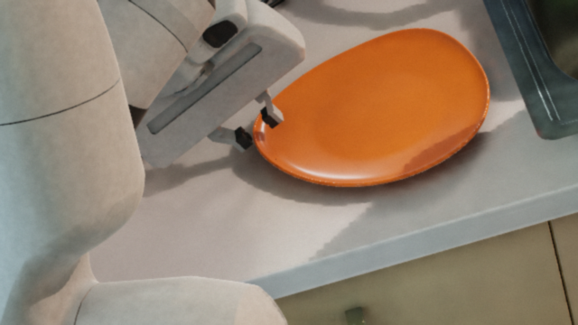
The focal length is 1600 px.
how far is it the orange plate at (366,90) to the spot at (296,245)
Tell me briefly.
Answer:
Just about 0.22 metres.
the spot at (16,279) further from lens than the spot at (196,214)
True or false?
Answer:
False.
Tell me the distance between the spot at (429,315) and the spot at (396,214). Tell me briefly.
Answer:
About 0.13 metres.
